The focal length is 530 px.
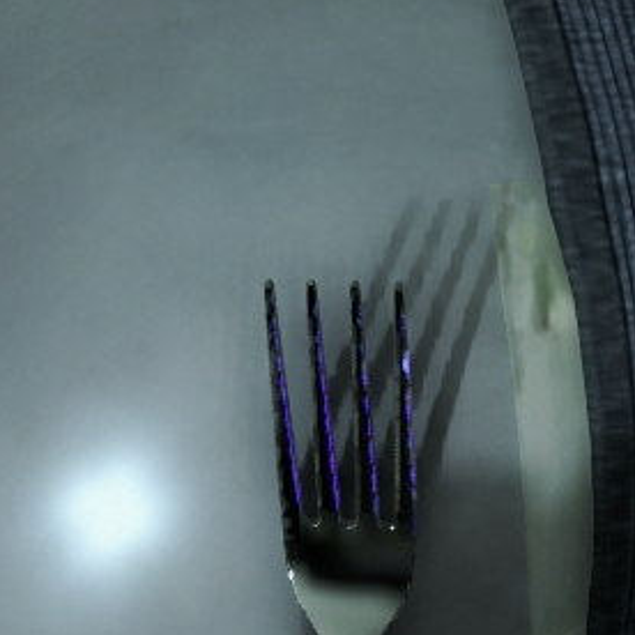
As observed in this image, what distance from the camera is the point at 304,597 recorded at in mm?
90

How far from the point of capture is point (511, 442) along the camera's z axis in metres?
0.086

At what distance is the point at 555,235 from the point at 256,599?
3.53 inches

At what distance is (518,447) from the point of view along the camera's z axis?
0.086 metres

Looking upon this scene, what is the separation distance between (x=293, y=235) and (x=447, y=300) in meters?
0.028

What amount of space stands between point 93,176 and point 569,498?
10.8cm

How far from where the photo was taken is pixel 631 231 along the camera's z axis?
0.078 m

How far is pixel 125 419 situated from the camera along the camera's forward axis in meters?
0.097

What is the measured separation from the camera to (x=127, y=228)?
0.306 ft

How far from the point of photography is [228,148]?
89 mm

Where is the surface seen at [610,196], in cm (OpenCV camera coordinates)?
(4.8, -2.2, 7.8)

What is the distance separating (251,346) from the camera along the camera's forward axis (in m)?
0.091

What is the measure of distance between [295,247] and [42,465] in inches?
2.78

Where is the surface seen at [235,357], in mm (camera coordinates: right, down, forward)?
(-14, 7, 92)
